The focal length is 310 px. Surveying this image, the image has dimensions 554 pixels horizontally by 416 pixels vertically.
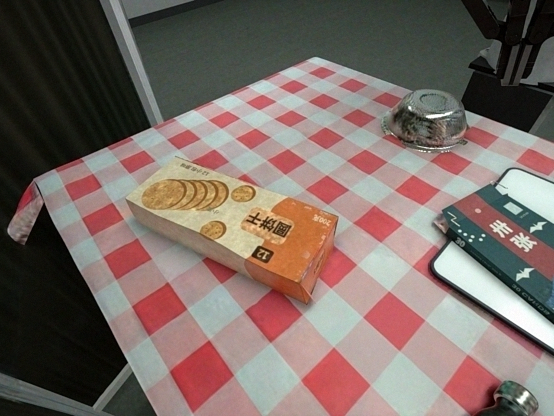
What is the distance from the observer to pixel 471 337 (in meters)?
0.277

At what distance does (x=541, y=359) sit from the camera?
0.861 ft

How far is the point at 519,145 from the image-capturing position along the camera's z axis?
17.63 inches

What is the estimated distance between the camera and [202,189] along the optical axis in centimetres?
34.8

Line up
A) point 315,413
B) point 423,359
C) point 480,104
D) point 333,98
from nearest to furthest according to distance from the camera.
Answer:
point 315,413
point 423,359
point 333,98
point 480,104

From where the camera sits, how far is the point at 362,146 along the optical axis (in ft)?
1.534

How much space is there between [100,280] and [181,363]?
0.139 m

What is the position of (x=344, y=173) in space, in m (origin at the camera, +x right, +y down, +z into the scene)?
(0.094, -0.049, 0.429)

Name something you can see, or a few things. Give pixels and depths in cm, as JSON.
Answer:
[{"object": "whiteboard", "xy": [529, 320], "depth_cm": 27.9}]

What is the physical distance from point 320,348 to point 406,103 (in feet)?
1.226

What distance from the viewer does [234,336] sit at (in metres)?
0.287

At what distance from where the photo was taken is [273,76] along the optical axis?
2.105 ft

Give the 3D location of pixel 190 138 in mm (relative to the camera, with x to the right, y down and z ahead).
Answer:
(-143, -114, 505)

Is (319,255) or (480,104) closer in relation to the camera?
(319,255)

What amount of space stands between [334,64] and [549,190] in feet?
1.493

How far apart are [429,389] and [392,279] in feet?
0.332

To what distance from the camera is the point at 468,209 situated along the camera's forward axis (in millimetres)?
350

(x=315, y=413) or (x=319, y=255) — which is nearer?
(x=315, y=413)
